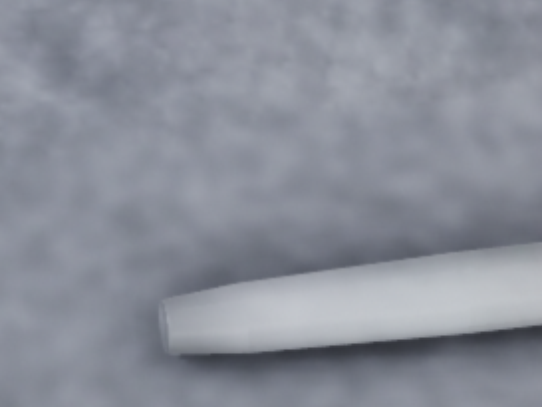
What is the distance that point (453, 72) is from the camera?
552 mm

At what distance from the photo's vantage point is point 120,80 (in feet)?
1.787

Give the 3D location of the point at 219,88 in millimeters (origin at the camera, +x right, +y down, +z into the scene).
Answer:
(-8, -18, 546)

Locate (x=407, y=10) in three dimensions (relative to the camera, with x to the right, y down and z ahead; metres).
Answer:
(0.022, -0.030, 0.557)

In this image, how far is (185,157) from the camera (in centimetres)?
54.0

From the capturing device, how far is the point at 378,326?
1.707 ft

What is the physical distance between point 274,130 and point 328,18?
0.022 metres

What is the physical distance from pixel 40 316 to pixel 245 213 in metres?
0.036

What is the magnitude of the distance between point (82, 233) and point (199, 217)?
1.8cm

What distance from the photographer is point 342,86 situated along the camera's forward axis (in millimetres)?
549

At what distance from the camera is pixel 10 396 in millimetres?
518

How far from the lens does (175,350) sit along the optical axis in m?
0.518

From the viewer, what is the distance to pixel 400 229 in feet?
1.765

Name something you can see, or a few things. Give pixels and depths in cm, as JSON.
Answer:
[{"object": "tapered rod", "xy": [362, 302], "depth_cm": 51.9}]

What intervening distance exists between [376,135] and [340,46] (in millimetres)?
17
